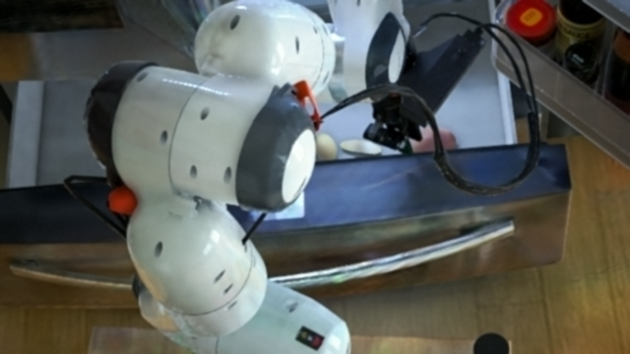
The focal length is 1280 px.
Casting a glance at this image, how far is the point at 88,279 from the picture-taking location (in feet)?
6.057

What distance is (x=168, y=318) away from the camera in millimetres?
1365

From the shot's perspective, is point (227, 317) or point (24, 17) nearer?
point (227, 317)

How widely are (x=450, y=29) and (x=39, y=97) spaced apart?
694mm

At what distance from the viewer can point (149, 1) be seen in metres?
1.769

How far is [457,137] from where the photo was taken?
203.2 centimetres

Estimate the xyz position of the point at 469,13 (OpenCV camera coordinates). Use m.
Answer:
(0.258, -0.274, 2.149)

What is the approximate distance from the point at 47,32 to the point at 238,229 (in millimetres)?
732

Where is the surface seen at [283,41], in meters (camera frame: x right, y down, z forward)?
(-0.029, -0.126, 1.195)

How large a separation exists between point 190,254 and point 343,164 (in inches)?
27.21

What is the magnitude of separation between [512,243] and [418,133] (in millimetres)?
239

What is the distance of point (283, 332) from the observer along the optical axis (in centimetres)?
136.7

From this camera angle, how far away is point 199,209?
117.6cm

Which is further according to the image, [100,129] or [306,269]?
[306,269]

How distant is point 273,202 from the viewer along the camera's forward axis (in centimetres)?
113.1

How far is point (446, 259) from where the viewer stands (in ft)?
6.245

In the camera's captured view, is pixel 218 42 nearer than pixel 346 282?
Yes
